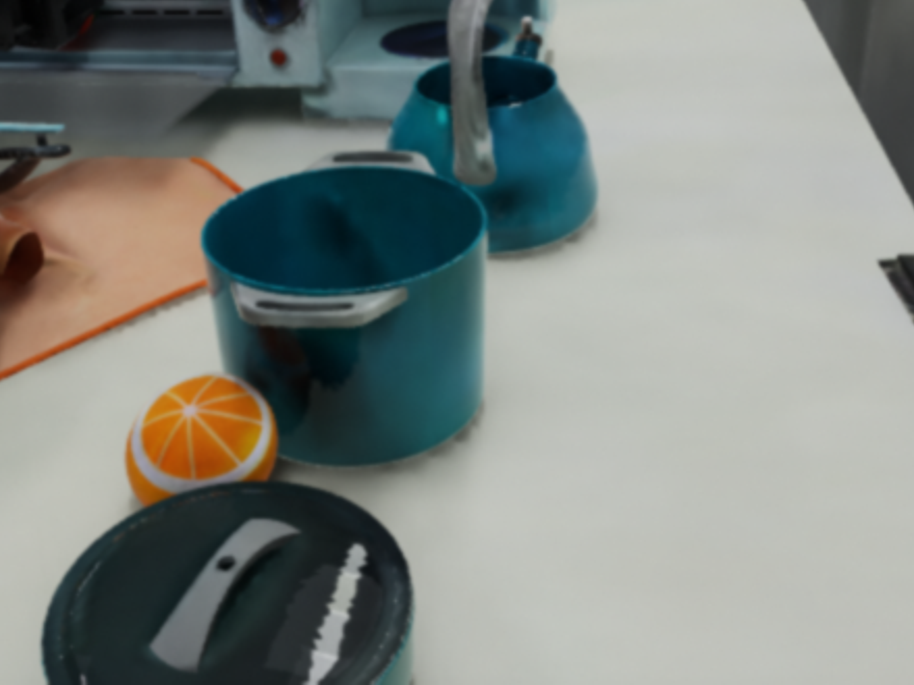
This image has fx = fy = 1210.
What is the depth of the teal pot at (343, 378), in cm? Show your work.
Physical size ≈ 10.6 cm
Edges: (212, 309), (486, 309)
Size in the image = 486 - 212 = 274 px
Depth = focal length × physical size / size in the image = 1210 × 10.6 / 274 = 46.8 cm
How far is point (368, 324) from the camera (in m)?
0.439
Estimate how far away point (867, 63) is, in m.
1.716
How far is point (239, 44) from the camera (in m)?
0.782
